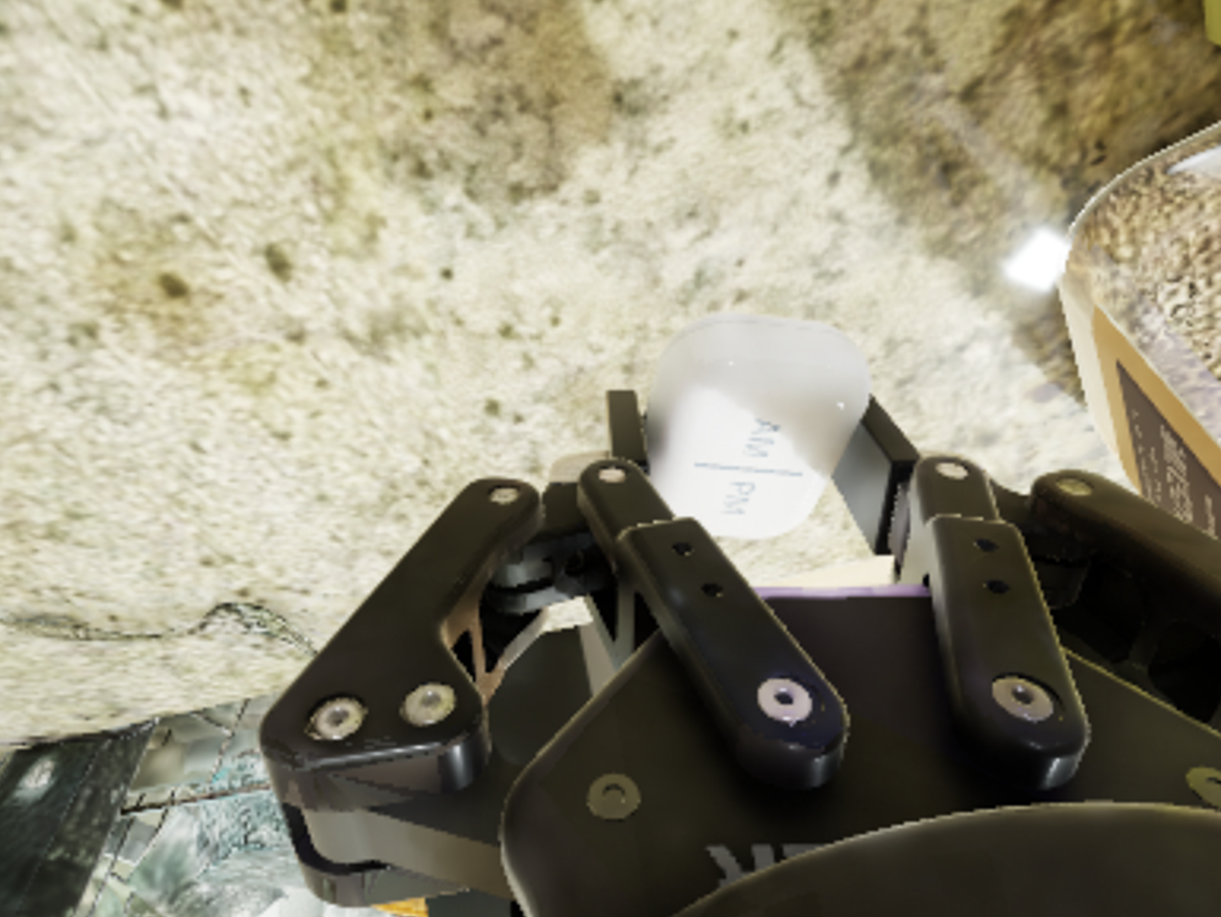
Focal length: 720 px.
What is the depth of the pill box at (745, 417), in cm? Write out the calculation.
Real span ≈ 4.5 cm
Opposite edges: (653, 371), (837, 463)
Span in pixels = sqrt((837 - 653)^2 + (463 - 371)^2) = 206 px
Distance = focal length * real span / span in pixels = 720 * 4.5 / 206 = 15.7 cm
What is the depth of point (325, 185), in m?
0.203
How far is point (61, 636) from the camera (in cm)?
35.7
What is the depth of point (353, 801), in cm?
7.7
